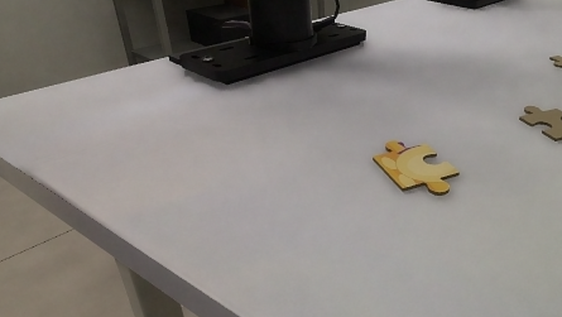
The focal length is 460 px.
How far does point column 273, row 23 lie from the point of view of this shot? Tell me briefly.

The distance from the camera to point column 273, row 23 is 46.3 cm.

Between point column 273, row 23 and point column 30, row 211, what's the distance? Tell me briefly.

The real-world distance between point column 273, row 23 and point column 30, row 211 is approximately 142.5 cm.

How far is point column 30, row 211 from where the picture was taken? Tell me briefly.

Point column 30, row 211 is at a depth of 167.6 cm.

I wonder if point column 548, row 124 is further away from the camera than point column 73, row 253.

Nope.

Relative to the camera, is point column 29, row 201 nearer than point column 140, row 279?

Nope.

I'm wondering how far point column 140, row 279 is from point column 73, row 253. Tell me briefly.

Measured point to point, point column 73, row 253 and point column 140, row 279 are 105.0 cm apart.

